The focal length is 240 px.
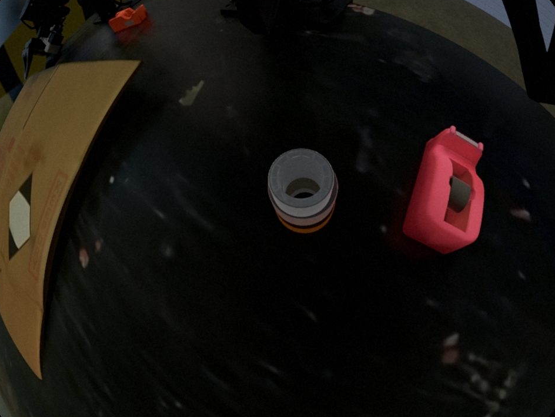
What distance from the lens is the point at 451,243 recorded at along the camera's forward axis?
0.459ft

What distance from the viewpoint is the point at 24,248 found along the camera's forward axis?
0.611 ft

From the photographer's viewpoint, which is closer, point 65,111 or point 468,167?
point 468,167

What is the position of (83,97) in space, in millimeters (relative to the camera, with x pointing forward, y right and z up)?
(227, -271, 155)

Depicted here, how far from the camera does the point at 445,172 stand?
0.460 ft

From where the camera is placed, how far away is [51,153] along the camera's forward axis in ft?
0.699

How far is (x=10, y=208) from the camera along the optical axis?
0.689ft

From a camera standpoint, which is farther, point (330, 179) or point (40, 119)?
point (40, 119)

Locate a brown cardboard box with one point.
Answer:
(62,142)

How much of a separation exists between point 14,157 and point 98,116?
0.259 m

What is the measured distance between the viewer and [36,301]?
18.0 cm

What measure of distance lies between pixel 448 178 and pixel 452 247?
5.1cm

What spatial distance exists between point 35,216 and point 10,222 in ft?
0.357

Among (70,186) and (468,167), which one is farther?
(70,186)

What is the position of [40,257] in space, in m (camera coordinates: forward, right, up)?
(0.186, -0.296, -0.061)

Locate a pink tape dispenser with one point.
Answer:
(433,199)

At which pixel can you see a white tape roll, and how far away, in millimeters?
[313,204], 125 millimeters

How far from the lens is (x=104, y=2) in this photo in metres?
0.370

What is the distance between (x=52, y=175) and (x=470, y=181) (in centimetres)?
44.6

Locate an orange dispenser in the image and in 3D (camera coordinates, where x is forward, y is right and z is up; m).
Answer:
(120, 19), at (0.339, -0.364, 0.438)

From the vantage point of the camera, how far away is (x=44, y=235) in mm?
190
